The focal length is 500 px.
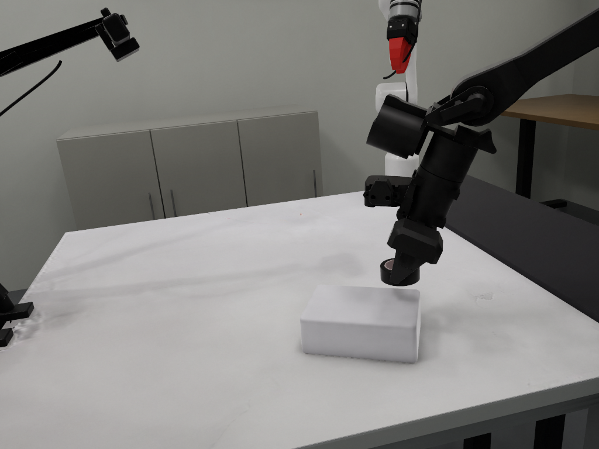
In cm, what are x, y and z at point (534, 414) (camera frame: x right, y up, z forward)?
(29.0, -23.4, 61.6)

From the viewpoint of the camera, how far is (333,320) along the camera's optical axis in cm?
65.7

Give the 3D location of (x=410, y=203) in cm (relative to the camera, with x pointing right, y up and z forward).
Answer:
(13.9, 2.7, 62.8)

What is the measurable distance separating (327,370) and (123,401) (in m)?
0.257

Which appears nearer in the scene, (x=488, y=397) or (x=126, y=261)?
(x=488, y=397)

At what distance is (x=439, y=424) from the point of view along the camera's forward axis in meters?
0.558

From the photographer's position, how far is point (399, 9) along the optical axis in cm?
101.0

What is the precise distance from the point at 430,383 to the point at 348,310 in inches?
5.50

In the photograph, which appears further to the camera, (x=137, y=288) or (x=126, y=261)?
(x=126, y=261)

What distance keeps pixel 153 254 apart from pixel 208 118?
154.0 cm

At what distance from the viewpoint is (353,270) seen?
925 mm

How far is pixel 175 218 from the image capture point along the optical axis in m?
1.318

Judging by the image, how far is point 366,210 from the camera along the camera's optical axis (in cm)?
125.7

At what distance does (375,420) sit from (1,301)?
65.4 cm

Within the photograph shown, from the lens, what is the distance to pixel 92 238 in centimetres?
121.7

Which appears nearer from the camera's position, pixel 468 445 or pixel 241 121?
pixel 468 445

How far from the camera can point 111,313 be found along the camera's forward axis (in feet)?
2.758
